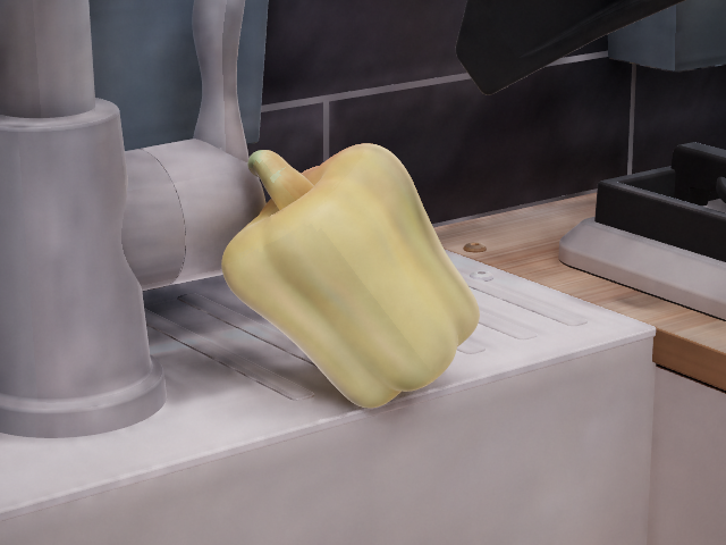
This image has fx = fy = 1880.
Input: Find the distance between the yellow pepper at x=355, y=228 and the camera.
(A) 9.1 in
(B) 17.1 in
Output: B
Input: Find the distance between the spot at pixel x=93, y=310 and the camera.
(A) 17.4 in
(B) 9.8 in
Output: A
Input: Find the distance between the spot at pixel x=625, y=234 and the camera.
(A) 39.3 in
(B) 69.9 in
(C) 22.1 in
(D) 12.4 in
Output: C
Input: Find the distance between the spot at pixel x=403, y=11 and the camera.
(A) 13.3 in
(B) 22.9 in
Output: B
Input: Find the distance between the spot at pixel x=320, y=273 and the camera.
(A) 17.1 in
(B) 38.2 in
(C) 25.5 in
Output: A
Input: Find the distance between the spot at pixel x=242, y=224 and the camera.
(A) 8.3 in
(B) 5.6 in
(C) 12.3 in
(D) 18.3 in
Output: D
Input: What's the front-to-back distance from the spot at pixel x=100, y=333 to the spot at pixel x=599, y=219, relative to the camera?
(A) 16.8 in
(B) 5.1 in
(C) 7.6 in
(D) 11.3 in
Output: B
